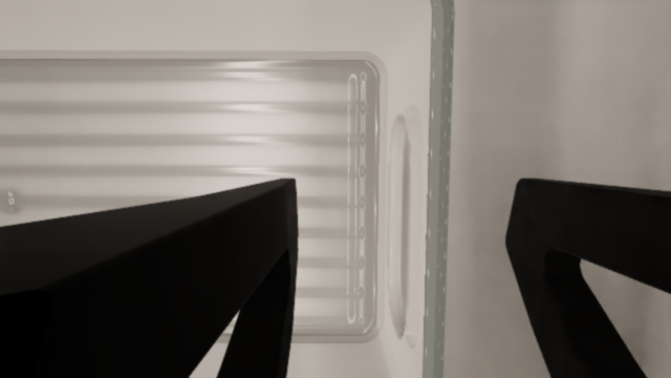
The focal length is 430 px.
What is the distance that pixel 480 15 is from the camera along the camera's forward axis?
135mm

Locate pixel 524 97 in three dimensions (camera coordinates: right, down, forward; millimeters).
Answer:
(61, -29, 138)

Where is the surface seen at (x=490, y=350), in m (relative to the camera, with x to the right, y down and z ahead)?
(0.053, 0.055, 0.147)

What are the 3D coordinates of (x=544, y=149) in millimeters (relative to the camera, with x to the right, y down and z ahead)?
(68, -13, 140)

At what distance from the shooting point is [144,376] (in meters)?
0.021

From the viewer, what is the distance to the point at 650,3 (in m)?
0.135

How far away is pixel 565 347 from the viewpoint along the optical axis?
6.2 cm

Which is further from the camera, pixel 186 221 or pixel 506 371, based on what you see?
pixel 506 371

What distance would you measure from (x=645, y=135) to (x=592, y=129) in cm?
1.7

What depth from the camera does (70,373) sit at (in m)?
0.016

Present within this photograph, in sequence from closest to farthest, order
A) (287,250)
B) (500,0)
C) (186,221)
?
1. (186,221)
2. (287,250)
3. (500,0)

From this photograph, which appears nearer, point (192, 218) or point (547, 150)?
point (192, 218)

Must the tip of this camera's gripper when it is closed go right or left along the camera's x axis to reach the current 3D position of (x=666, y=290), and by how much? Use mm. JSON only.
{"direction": "right", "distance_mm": 21}

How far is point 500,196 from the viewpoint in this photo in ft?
0.464

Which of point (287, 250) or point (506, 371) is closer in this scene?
point (287, 250)

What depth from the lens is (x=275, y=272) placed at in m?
0.067

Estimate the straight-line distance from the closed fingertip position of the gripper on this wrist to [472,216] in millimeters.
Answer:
70

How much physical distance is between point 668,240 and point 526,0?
0.115 m

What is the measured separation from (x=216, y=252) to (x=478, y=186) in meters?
0.123

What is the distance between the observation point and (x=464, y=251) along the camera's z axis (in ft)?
0.471

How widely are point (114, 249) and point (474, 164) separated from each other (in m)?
0.133

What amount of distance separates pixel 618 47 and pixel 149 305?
160mm

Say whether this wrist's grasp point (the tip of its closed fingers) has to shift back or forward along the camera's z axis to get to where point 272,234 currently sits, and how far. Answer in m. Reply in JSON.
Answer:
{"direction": "back", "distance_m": 0.028}

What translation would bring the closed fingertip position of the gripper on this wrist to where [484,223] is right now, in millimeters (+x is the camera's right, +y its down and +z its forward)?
(37, 7, 62)

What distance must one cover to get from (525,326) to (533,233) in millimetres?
90

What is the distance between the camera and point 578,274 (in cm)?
6.7

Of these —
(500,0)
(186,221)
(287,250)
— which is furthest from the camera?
(500,0)
